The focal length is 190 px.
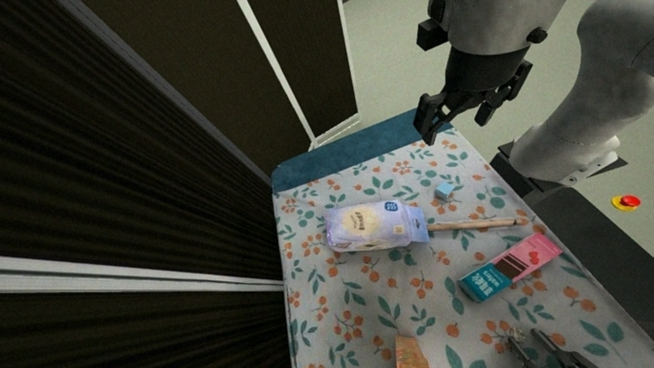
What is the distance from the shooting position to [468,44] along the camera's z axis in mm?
198

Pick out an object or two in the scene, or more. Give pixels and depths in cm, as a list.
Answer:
- wooden rolling pin [499, 221]: 49.5 cm
- purple tissue pack [367, 230]: 50.5 cm

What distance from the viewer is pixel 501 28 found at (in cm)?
17.4

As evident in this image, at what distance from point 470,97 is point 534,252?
0.417 metres

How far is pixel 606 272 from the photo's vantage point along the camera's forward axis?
2.611 feet

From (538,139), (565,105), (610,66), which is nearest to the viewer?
(610,66)

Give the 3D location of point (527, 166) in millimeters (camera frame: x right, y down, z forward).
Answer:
(554, -48, 529)

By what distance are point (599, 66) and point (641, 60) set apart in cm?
4.8

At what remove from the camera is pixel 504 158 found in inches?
23.16

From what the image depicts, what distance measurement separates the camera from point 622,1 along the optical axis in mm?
295

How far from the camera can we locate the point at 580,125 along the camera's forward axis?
1.294 feet

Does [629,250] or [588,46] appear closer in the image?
[588,46]

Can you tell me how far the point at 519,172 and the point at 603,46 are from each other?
31.5cm

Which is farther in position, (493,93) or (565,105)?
(565,105)

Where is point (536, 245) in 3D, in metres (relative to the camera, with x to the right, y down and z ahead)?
(0.474, 0.139, 0.432)

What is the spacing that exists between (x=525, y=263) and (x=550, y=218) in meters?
0.826

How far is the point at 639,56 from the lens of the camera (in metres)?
0.294

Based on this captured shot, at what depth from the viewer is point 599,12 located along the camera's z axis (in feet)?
1.041
